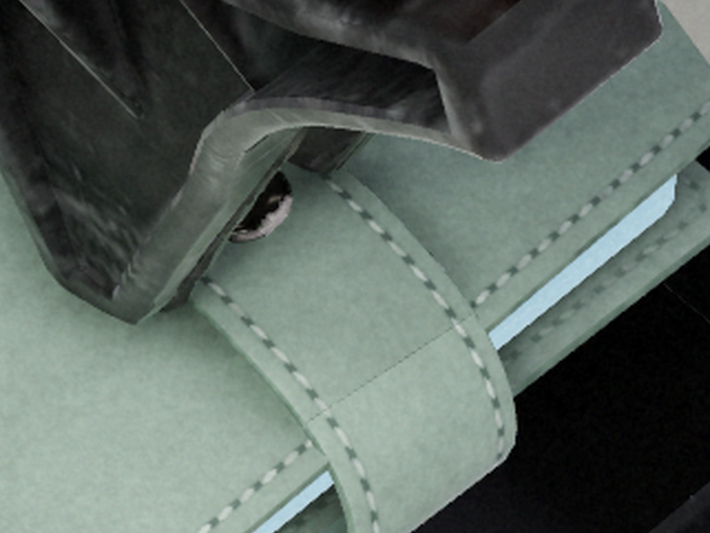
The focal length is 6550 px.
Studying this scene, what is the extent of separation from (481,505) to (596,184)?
116mm

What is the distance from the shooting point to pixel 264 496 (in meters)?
0.611

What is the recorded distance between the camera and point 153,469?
613mm

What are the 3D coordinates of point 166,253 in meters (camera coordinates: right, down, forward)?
(-0.017, -0.001, 0.597)

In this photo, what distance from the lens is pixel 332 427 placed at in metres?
0.615

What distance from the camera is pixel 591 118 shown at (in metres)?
0.639

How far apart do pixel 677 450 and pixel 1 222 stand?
142mm

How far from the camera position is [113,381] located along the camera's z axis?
0.618 m

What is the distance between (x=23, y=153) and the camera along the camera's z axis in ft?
2.002

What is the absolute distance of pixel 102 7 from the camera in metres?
0.582

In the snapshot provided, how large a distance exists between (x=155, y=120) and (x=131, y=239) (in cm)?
2.2

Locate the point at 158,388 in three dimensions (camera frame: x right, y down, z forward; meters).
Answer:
(-0.019, 0.011, 0.618)

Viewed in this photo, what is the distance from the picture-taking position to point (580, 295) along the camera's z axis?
25.58 inches

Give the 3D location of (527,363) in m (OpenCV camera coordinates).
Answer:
(0.017, 0.010, 0.645)

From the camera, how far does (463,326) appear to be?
62.3cm
